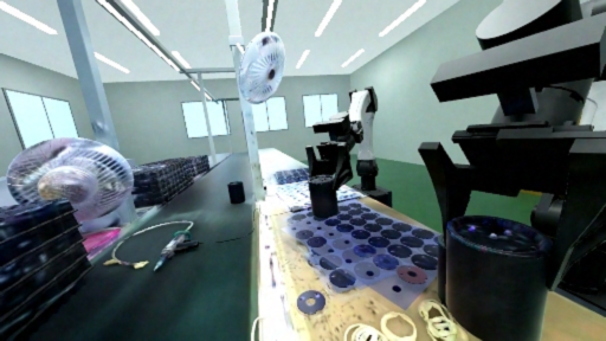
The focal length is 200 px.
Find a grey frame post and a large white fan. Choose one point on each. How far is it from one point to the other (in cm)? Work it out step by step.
Grey frame post: at (252, 145), depth ≈ 83.4 cm
Large white fan: at (257, 57), depth ≈ 49.6 cm
Gap across the image ≈ 19.7 cm
Depth gap = 83.4 - 49.6 = 33.8 cm
Total distance = √(gap across the image² + depth gap²) = √(19.7² + 33.8²) = 39.1 cm
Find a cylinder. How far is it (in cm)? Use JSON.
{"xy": [507, 261], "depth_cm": 16.1}
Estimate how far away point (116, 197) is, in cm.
63.6
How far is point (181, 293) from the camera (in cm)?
42.2
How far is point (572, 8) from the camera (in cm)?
14.8
